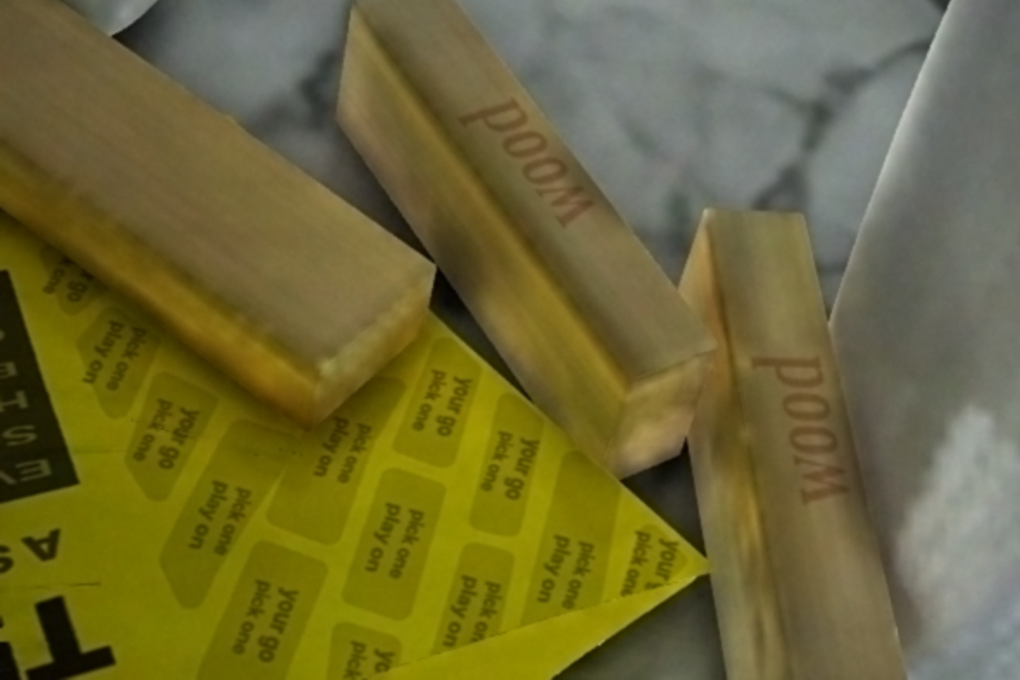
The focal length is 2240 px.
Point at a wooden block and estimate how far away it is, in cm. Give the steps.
Location: (202, 201)
Opposite edges: (120, 295), (239, 126)
Size in pixels = √((239 − 120)² + (295 − 126)²) = 207 px
Real size ≈ 2.8 cm
Distance from the camera = focal length × real size / size in pixels = 2240 × 2.8 / 207 = 30.3 cm
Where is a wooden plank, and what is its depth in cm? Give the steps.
Location: (408, 56)
Opposite edges: (350, 11), (682, 446)
Size in pixels = √((682 − 350)² + (446 − 11)²) = 547 px
Real size ≈ 7.9 cm
Distance from the camera = focal length × real size / size in pixels = 2240 × 7.9 / 547 = 32.4 cm
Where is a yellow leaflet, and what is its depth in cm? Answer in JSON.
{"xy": [528, 644], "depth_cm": 28.2}
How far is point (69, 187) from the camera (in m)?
0.299
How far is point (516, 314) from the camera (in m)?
0.310
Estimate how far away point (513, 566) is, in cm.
28.9
